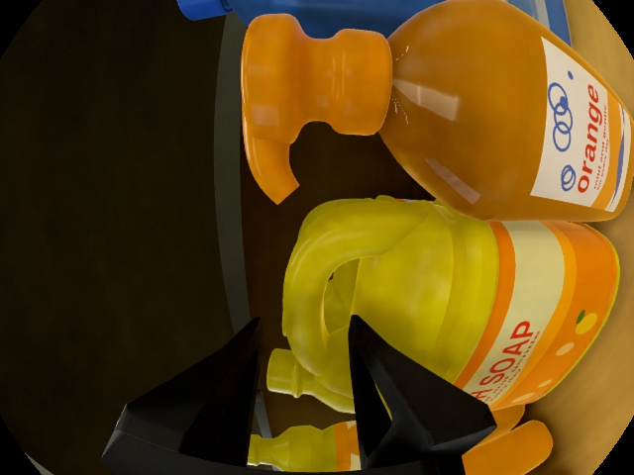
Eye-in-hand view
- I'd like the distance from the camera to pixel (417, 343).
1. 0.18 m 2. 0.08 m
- 2
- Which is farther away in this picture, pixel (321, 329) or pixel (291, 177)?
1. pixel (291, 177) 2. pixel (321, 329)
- 2
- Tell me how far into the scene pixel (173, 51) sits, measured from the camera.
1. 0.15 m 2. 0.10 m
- 1
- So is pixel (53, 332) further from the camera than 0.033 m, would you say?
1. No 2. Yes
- 2
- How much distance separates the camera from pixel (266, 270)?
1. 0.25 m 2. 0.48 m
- 2
